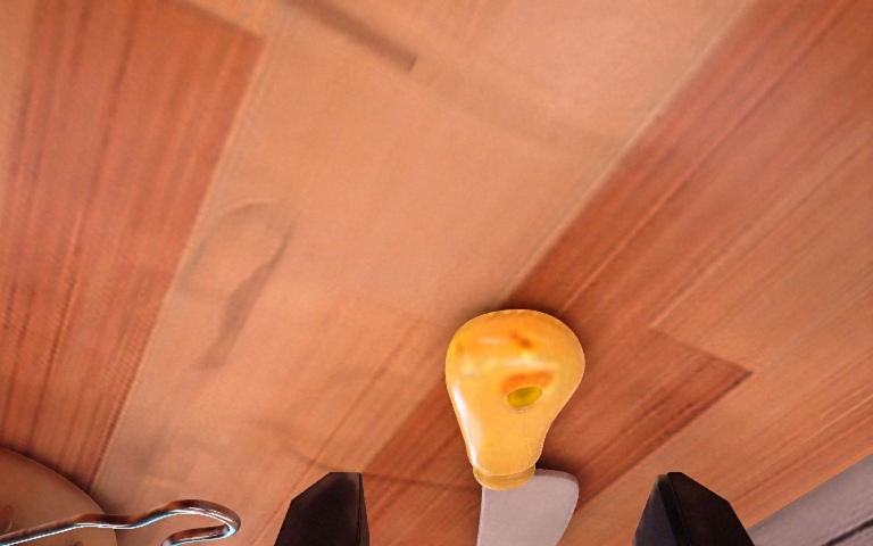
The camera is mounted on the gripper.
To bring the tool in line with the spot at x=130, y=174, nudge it left.
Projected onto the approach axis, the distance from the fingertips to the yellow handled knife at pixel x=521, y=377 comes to 0.8 in.
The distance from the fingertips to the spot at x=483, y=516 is 2.4 in.
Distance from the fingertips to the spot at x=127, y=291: 3.2 in.
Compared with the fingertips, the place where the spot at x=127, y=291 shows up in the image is higher.
